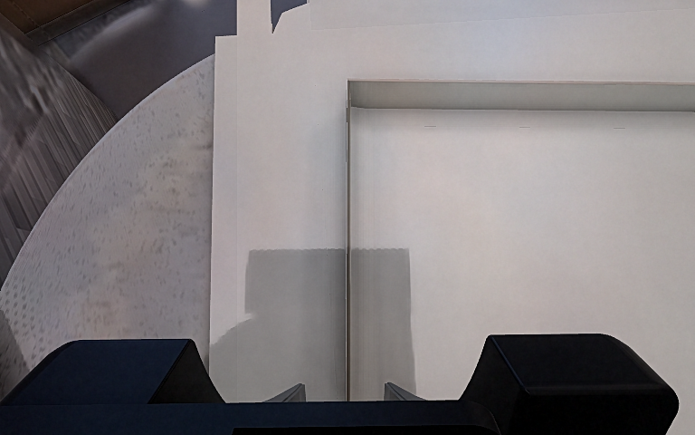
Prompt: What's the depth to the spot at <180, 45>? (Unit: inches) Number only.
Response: 47.1

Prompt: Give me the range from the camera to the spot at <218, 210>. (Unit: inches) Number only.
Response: 8.8

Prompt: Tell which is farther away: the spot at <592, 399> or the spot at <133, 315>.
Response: spot at <133, 315>

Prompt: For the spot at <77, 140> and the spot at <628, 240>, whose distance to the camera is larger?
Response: spot at <77, 140>

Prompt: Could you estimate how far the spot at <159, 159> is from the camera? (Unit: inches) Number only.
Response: 9.4

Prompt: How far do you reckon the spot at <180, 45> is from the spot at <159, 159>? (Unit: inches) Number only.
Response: 47.1

